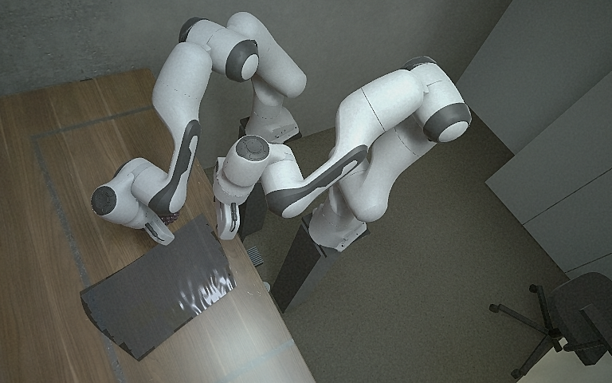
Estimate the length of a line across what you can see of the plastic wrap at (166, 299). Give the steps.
Actual size ≈ 26.0 cm
Opposite edges: (139, 257), (183, 325)
Size in pixels = √((183 - 139)² + (325 - 257)²) = 81 px
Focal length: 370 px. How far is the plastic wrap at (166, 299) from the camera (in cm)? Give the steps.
Depth = focal length × actual size / size in pixels = 370 × 26.0 / 81 = 118.8 cm
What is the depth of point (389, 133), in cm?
97.2
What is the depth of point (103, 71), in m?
1.516
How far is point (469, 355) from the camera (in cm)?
214.9
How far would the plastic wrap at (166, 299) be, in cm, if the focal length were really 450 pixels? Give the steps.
Depth = focal length × actual size / size in pixels = 450 × 26.0 / 81 = 144.4 cm
